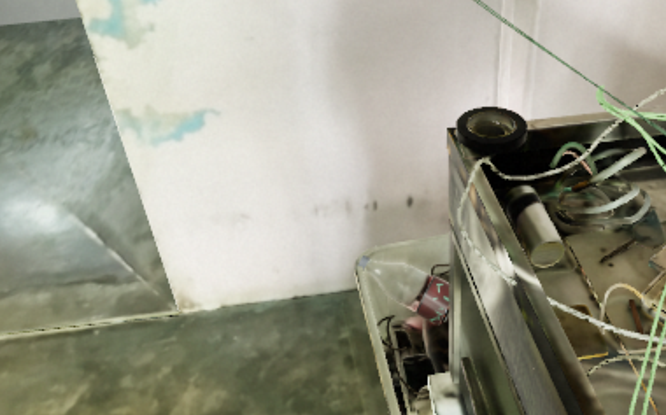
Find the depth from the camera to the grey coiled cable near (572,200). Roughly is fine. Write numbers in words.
Seventy centimetres.

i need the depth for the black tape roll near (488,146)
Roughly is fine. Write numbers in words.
Sixty-five centimetres.

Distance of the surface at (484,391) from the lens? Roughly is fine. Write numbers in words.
Seventy-seven centimetres.

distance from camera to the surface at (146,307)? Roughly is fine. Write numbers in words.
One hundred ninety-three centimetres.

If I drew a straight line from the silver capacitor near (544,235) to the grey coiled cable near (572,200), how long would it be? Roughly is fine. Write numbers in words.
Nine centimetres.

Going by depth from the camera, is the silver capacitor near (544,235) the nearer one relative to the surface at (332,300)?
Yes.

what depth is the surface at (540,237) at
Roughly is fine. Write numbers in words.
Sixty-three centimetres.

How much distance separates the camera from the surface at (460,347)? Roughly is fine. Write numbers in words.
Eighty-eight centimetres.

